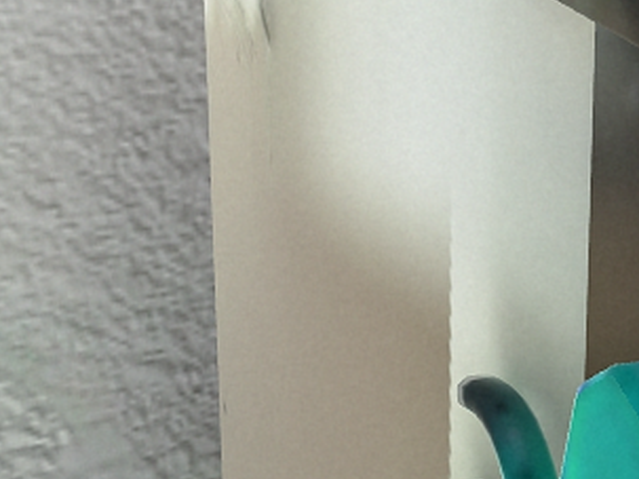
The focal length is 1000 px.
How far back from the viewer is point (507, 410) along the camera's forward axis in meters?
0.14

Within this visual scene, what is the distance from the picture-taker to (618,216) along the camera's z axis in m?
0.12

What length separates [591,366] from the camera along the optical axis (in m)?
0.12

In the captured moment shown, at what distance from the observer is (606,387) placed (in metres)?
0.10

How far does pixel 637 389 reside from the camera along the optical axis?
0.322 feet
